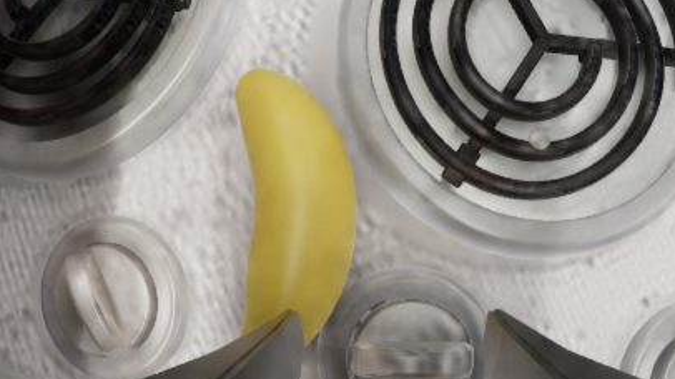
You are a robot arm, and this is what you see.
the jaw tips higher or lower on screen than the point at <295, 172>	lower
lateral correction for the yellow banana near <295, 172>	left
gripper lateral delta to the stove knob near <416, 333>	0.6 cm to the right
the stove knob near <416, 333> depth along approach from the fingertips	2.2 cm
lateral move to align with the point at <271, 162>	3.2 cm to the left
